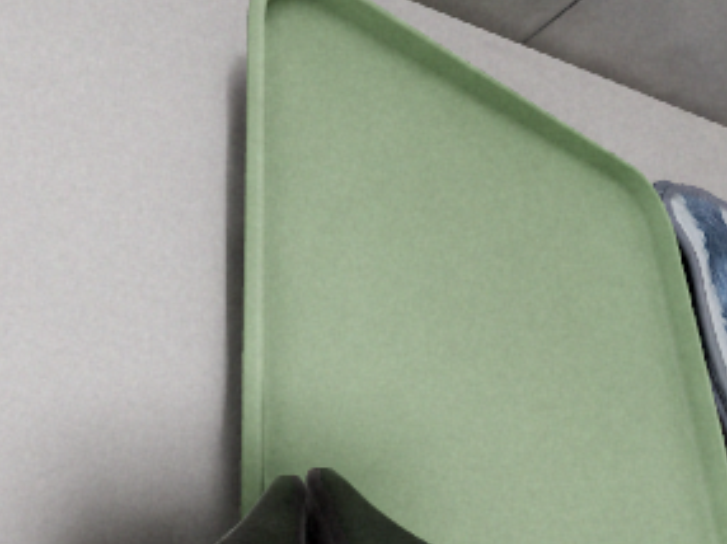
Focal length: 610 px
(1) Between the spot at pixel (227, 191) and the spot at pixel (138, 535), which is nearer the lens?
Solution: The spot at pixel (138, 535).
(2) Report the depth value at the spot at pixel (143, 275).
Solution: 0.172 m.
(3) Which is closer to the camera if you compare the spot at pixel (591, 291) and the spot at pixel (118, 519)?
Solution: The spot at pixel (118, 519).
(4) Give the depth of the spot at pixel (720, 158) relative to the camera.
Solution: 0.499 m.
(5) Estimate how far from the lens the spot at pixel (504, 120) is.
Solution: 0.292 m.
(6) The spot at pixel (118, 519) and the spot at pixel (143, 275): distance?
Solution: 0.068 m.
